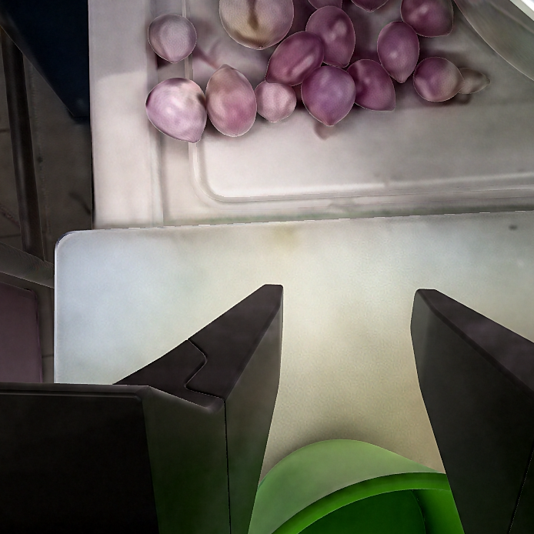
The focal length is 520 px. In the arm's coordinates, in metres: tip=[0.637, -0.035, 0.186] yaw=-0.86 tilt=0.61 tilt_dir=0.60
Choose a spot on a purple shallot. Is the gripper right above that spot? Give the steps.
Purple shallot: at (175, 101)
Going straight down, the gripper lands at: (301, 336)
Offset right in the picture ~ -0.059 m
Offset up in the picture ~ 0.101 m
Picture right, in the arm's axes = (cos(yaw), sin(yaw)) = (cos(-0.86), sin(-0.86)) = (0.652, -0.758)
Picture up, in the arm's axes = (-sin(yaw), cos(yaw)) = (0.758, 0.652)
Move = offset right * picture right + offset up * picture up = -0.059 * (0.652, -0.758) + 0.101 * (0.758, 0.652) = (0.038, 0.111) m
Goal = tip + move = (0.637, -0.035) + (0.038, 0.111) = (0.675, 0.076) m
Distance to move = sqrt(0.038**2 + 0.111**2) = 0.117 m
Lined up (within 0.02 m)? 0.117 >= 0.02, so no
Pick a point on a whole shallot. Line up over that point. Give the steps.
Whole shallot: at (325, 21)
Going straight down, the gripper lands at: (301, 336)
Offset right in the picture ~ 0.007 m
Offset up in the picture ~ 0.146 m
Picture right, in the arm's axes = (cos(yaw), sin(yaw)) = (cos(-0.86), sin(-0.86)) = (0.652, -0.758)
Picture up, in the arm's axes = (-sin(yaw), cos(yaw)) = (0.758, 0.652)
Move = offset right * picture right + offset up * picture up = 0.007 * (0.652, -0.758) + 0.146 * (0.758, 0.652) = (0.115, 0.090) m
Goal = tip + move = (0.637, -0.035) + (0.115, 0.090) = (0.752, 0.055) m
Distance to move = sqrt(0.115**2 + 0.090**2) = 0.146 m
Lined up to begin with (within 0.02 m)? 0.146 >= 0.02, so no
